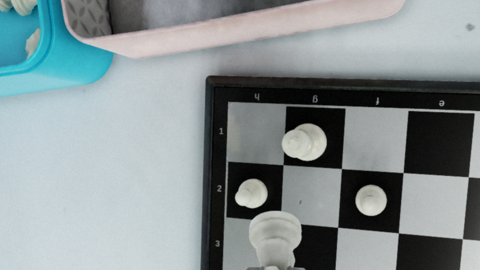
width of the white pawn at (x=373, y=197): 1.6 cm
the white pawn at (x=373, y=197) camera depth: 23.6 cm
